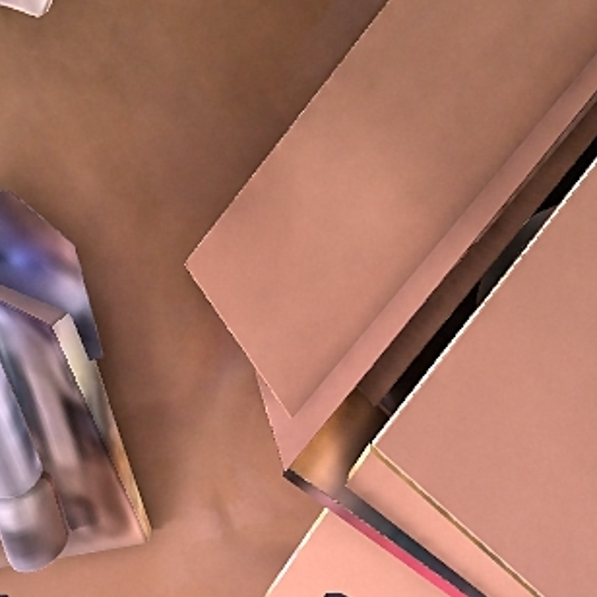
what is distance of pixel [206, 487] to the camera
Approximately 0.234 meters.
If I'm looking through this camera, how far away is pixel [596, 194]?
0.144 meters or so.
What's the z-distance of pixel [194, 179] from the camera?
The depth is 0.202 meters.
